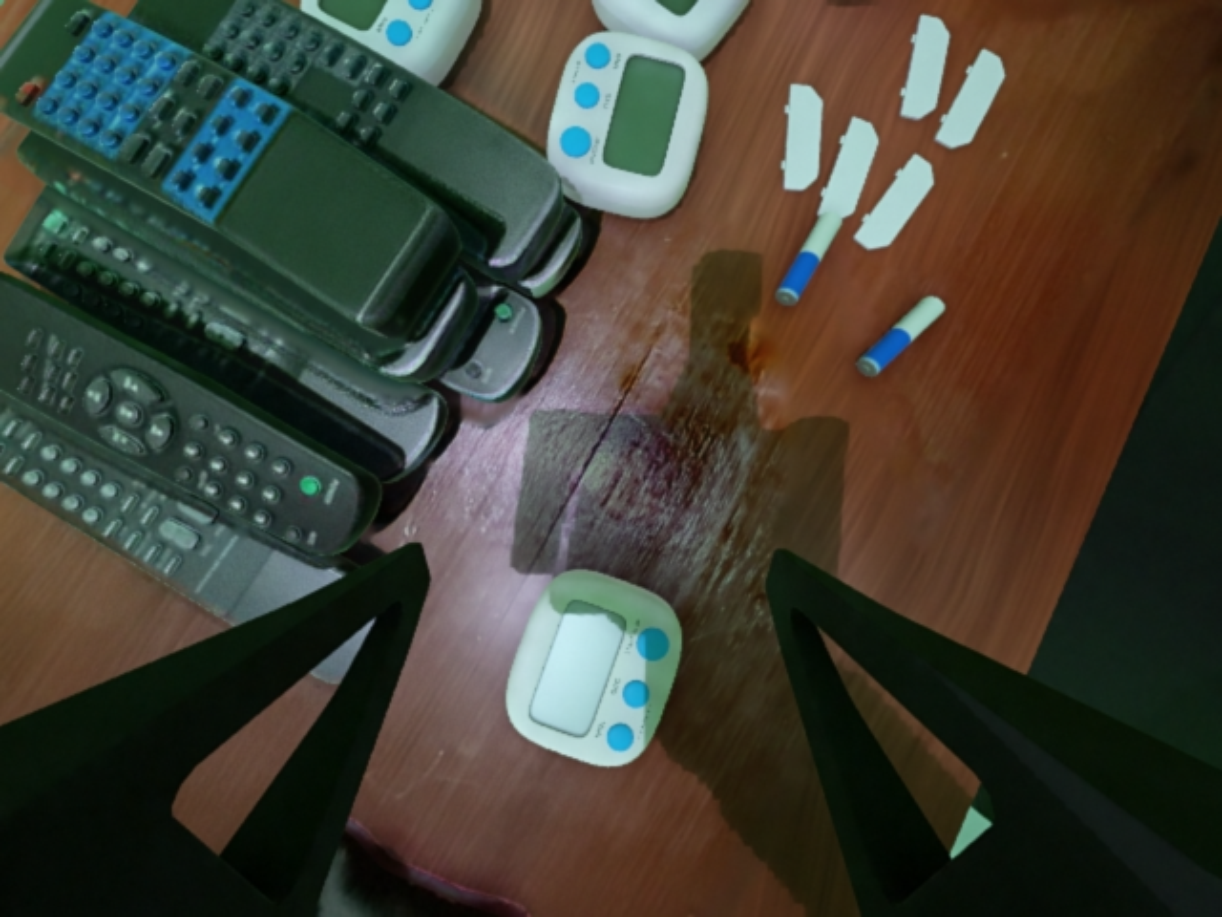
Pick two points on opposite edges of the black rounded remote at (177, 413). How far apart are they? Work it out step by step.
Real size ≈ 4.1 cm
Opposite edges: (148, 469), (199, 372)
Size in pixels = √((199 − 148)² + (469 − 372)²) = 110 px
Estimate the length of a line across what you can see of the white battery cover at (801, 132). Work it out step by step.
Real size ≈ 5.2 cm
Opposite edges: (798, 190), (805, 86)
Size in pixels = √((805 − 798)² + (190 − 86)²) = 104 px
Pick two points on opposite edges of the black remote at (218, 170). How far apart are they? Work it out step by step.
Real size ≈ 4.7 cm
Opposite edges: (191, 217), (266, 91)
Size in pixels = √((266 − 191)² + (217 − 91)²) = 147 px
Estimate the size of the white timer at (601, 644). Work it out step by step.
Real size ≈ 7.3 cm
Opposite edges: (565, 754), (623, 580)
Size in pixels = √((623 − 565)² + (754 − 580)²) = 183 px
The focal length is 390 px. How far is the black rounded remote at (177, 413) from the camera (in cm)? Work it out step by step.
Depth = focal length × real size / size in pixels = 390 × 4.1 / 110 = 14.5 cm
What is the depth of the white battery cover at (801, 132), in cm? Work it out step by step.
Depth = focal length × real size / size in pixels = 390 × 5.2 / 104 = 19.5 cm
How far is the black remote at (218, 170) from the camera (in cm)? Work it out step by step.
Depth = focal length × real size / size in pixels = 390 × 4.7 / 147 = 12.5 cm
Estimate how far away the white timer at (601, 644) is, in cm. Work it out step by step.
Depth = focal length × real size / size in pixels = 390 × 7.3 / 183 = 15.6 cm
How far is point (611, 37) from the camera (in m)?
0.17
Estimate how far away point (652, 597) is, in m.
0.17
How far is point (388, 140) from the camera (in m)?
0.15
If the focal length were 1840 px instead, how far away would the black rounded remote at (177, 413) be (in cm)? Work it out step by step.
Depth = focal length × real size / size in pixels = 1840 × 4.1 / 110 = 68.6 cm
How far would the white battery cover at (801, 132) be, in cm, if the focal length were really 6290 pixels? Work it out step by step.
Depth = focal length × real size / size in pixels = 6290 × 5.2 / 104 = 314.5 cm
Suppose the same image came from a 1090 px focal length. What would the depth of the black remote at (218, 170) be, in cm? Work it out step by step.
Depth = focal length × real size / size in pixels = 1090 × 4.7 / 147 = 34.9 cm
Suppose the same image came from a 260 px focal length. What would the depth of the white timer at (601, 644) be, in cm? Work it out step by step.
Depth = focal length × real size / size in pixels = 260 × 7.3 / 183 = 10.4 cm
